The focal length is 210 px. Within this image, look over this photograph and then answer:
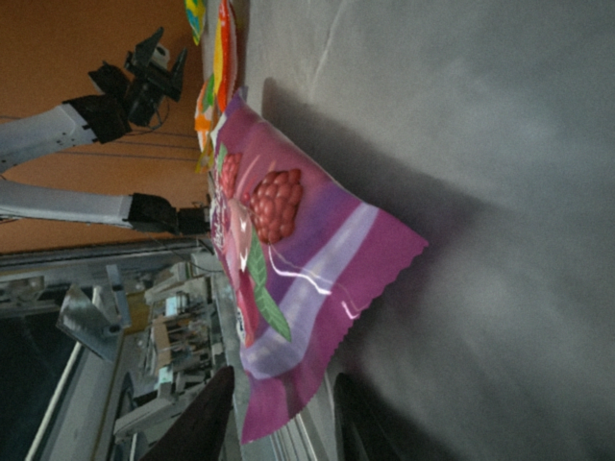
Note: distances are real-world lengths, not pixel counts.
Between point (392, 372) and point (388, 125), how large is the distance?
0.073 meters

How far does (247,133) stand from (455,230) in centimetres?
8.4

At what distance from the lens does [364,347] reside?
75mm

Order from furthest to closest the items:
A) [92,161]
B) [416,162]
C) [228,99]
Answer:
[92,161]
[228,99]
[416,162]

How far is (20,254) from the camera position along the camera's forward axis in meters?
0.589

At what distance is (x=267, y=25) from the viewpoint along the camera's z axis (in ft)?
0.422

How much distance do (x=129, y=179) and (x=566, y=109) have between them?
861mm

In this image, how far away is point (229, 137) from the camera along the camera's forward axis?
3.86 inches

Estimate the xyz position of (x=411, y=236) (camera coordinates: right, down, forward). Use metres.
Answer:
(0.019, 0.001, 0.039)

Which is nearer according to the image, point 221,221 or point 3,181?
point 221,221

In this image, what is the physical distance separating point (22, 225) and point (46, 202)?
403 millimetres

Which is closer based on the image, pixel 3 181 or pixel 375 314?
pixel 375 314

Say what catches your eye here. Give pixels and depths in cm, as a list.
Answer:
- small red snack packet (227,81): 18.0 cm
- purple candy bag (310,248): 5.7 cm
- green snack bag (196,21): 36.1 cm

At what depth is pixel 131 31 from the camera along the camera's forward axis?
1.672ft

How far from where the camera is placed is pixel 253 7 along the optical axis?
5.88 inches

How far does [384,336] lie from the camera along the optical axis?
6.6cm

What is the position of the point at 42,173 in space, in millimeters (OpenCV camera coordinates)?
(-703, -152, 554)

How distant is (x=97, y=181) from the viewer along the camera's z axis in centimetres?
61.2
